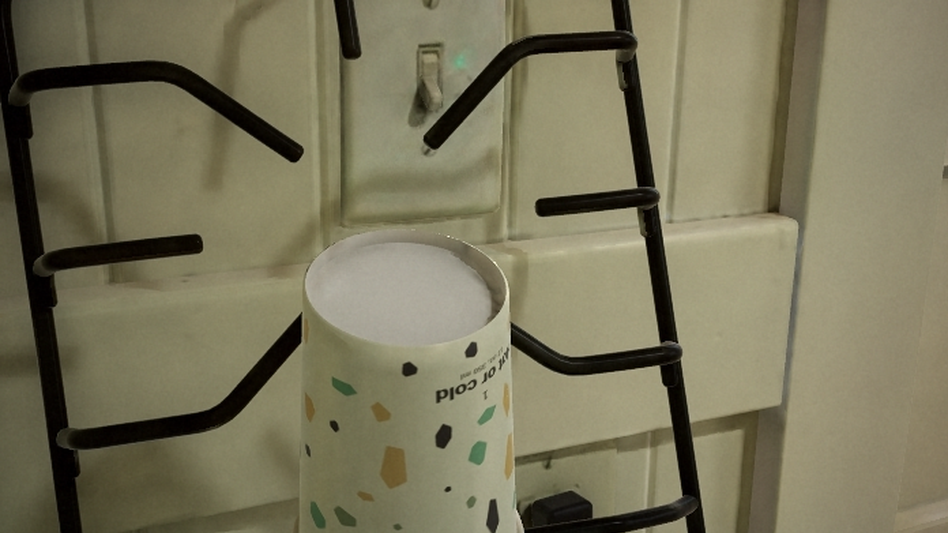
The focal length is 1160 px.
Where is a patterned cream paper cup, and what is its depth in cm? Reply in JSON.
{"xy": [409, 476], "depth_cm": 34.0}
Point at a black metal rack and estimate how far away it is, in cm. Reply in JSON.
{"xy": [15, 123], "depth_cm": 39.0}
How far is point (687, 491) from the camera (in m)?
0.45
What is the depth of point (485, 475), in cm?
35.4
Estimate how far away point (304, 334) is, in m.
0.34
